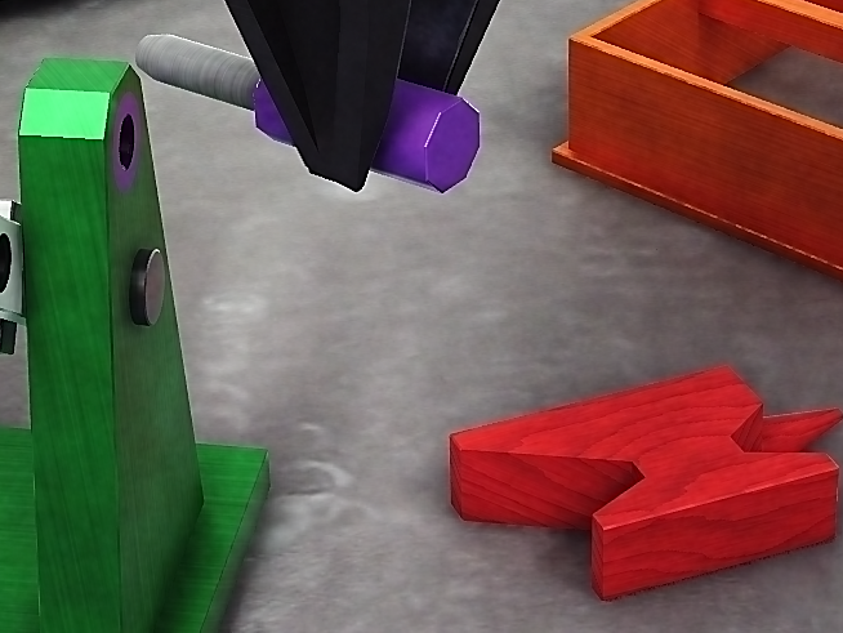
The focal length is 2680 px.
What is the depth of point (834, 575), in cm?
53.4
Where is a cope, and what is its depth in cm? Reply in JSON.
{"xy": [647, 72], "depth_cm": 65.5}
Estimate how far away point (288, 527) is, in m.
0.56
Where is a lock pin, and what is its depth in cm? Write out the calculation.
Pixel: (413, 139)
Edge pixels: (416, 185), (444, 92)
Span in pixels = √((444 - 416)² + (185 - 92)²) = 97 px
Actual span ≈ 1.5 cm
Depth = focal length × actual span / span in pixels = 2680 × 1.5 / 97 = 41.4 cm
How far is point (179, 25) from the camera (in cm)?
77.4
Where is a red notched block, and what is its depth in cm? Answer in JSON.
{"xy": [709, 503], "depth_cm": 52.8}
